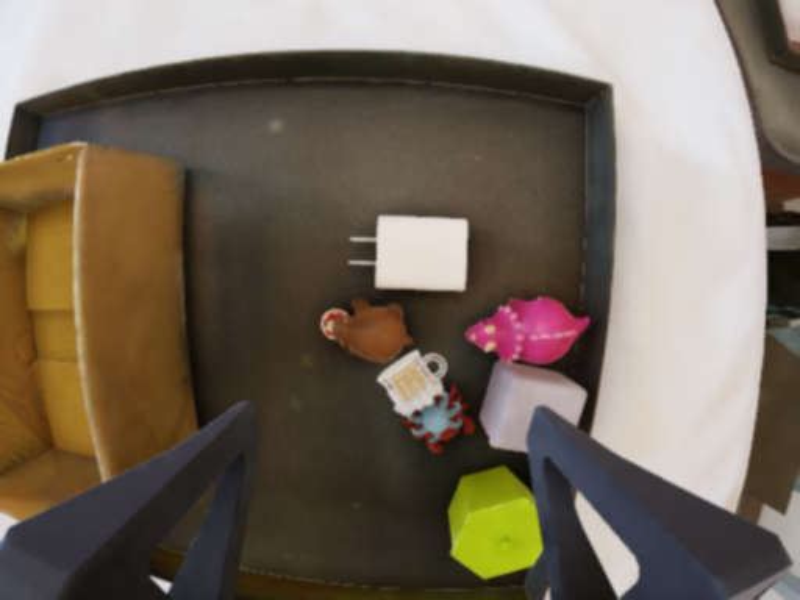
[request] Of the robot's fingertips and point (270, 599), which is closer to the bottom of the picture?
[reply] Point (270, 599).
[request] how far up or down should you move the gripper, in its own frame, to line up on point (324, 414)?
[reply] 78mm down.
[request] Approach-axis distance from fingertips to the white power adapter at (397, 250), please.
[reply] 102mm.
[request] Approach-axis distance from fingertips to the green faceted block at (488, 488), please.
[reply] 49mm.
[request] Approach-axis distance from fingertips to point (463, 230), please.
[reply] 106mm.
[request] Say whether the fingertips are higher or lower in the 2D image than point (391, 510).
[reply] Higher.
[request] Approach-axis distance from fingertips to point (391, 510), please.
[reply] 58mm.
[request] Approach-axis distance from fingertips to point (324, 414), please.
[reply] 84mm.
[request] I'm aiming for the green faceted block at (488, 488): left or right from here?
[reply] Right.
